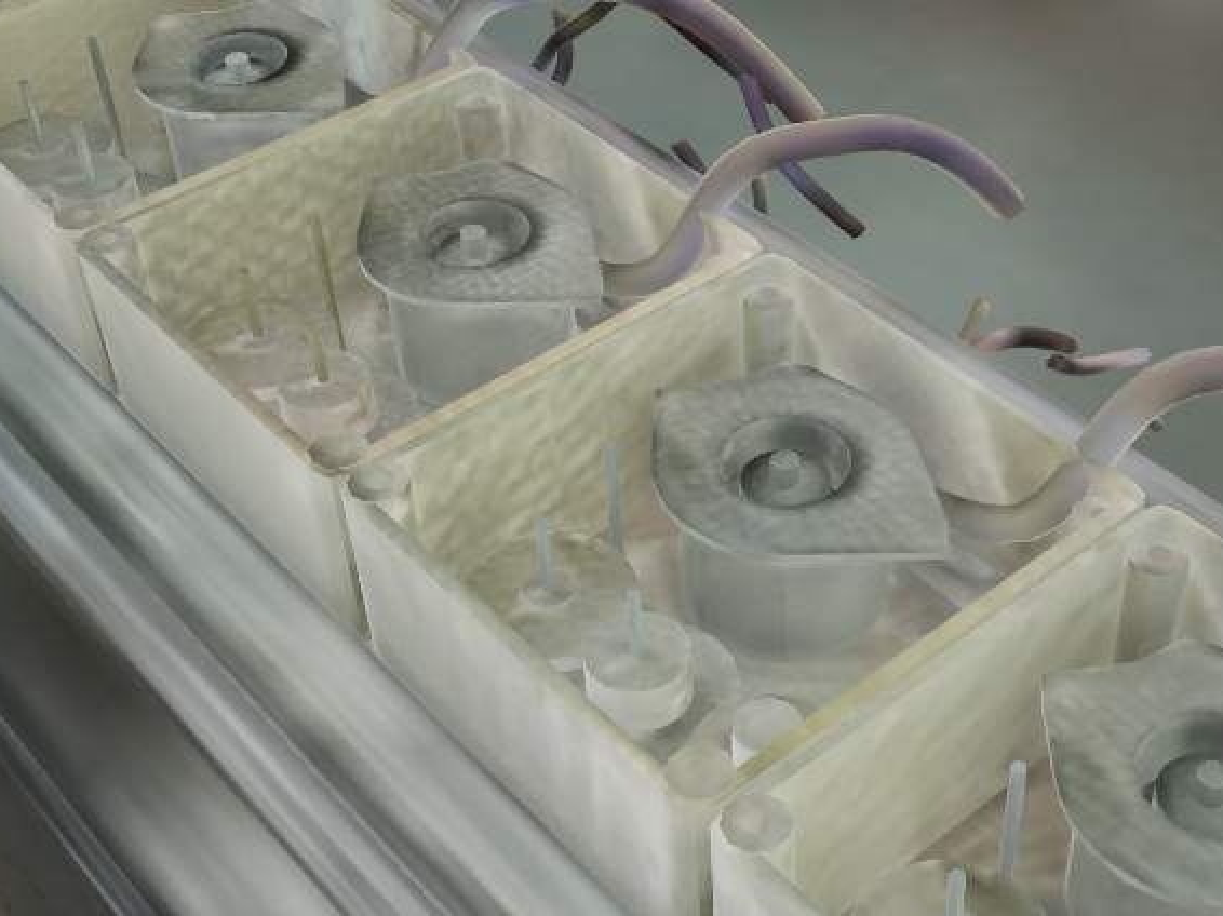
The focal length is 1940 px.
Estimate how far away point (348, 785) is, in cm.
17.3
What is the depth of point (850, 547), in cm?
17.2
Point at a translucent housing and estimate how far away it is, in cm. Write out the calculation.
Position in the image: (428, 217)
Opposite edges: (196, 478), (554, 108)
Size in the image = sqrt((554 - 196)^2 + (478 - 108)^2) = 515 px
Real size ≈ 5.7 cm
Distance from the camera = focal length * real size / size in the image = 1940 * 5.7 / 515 = 21.5 cm
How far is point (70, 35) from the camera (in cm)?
24.1
